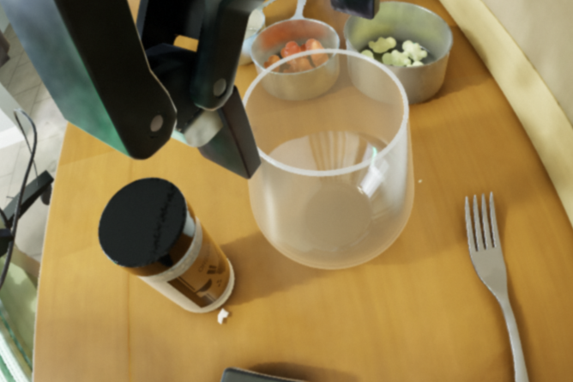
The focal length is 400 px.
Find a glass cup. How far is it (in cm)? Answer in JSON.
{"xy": [328, 209], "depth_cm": 16.0}
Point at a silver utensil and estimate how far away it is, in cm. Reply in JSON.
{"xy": [482, 262], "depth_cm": 21.6}
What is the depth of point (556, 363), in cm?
17.6
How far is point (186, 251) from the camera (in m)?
0.173
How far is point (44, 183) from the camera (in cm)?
138.2
